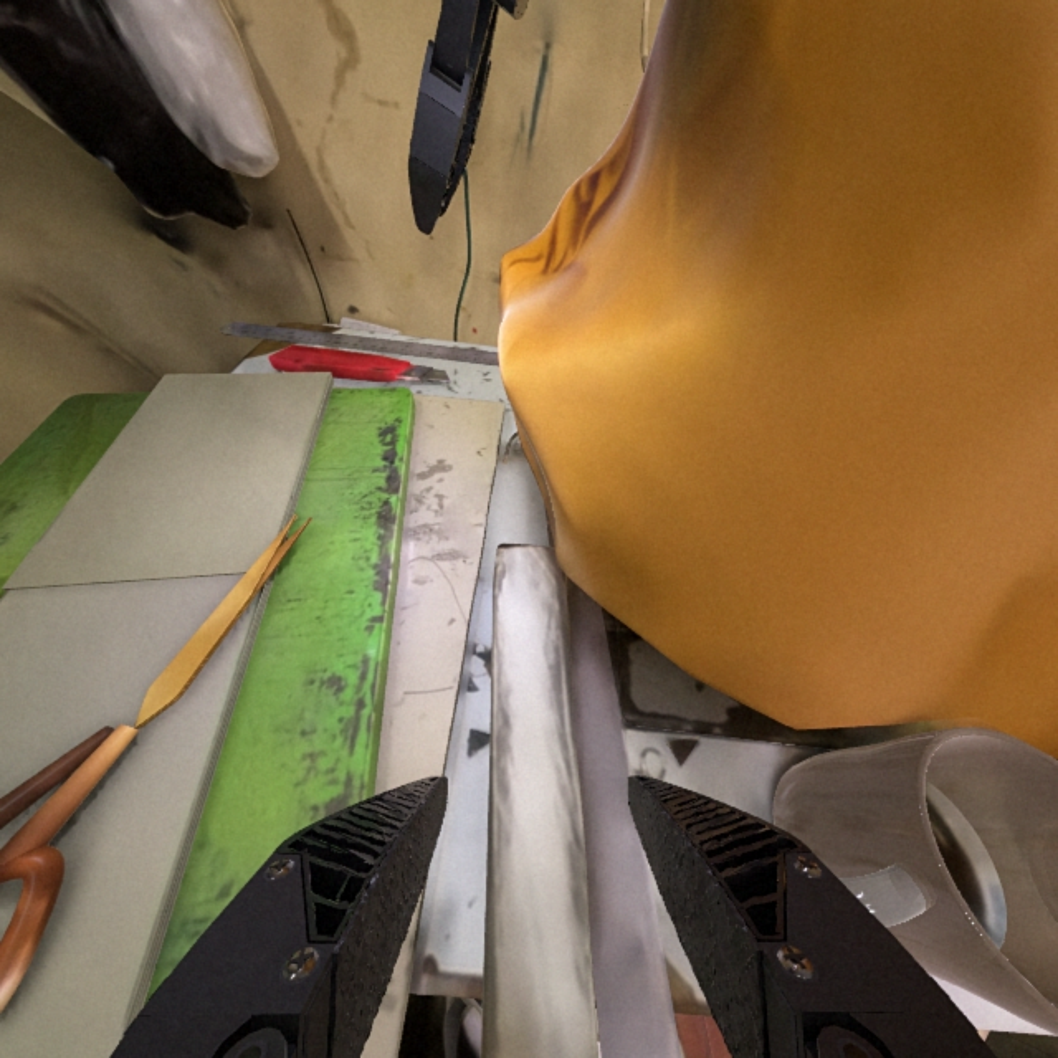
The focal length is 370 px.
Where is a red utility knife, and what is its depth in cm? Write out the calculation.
Position in the image: (367, 372)
Endpoints: (268, 356), (447, 375)
Size in pixels = √((447 - 268)² + (375 - 356)²) = 180 px
Real size ≈ 17.0 cm
Depth = focal length · real size / size in pixels = 370 · 17.0 / 180 = 34.9 cm
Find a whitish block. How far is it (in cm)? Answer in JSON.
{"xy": [518, 953], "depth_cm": 11.8}
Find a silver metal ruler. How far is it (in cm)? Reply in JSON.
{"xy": [242, 326], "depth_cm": 40.2}
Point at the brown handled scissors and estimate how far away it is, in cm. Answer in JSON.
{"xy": [23, 853], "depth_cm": 12.5}
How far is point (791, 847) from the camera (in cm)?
8.5
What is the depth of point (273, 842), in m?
0.15
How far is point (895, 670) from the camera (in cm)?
10.4
